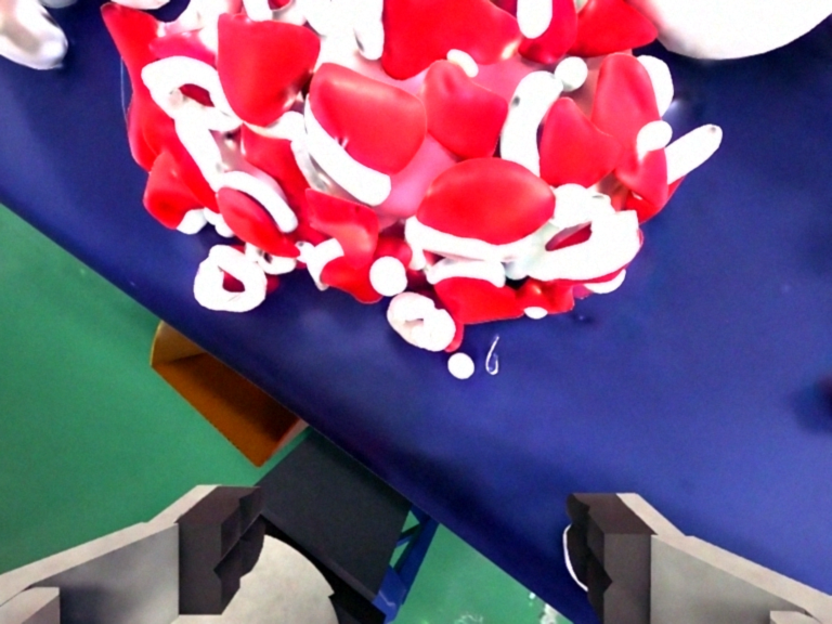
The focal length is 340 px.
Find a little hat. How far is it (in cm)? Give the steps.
Location: (246, 53)
Opposite edges: (216, 63), (306, 80)
Span in pixels = √((306 − 216)² + (80 − 63)²) = 92 px
True span ≈ 4.7 cm
Depth = focal length × true span ÷ span in pixels = 340 × 4.7 ÷ 92 = 17.4 cm
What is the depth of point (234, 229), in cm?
20.8
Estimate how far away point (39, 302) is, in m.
1.35
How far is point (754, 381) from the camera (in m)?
0.19
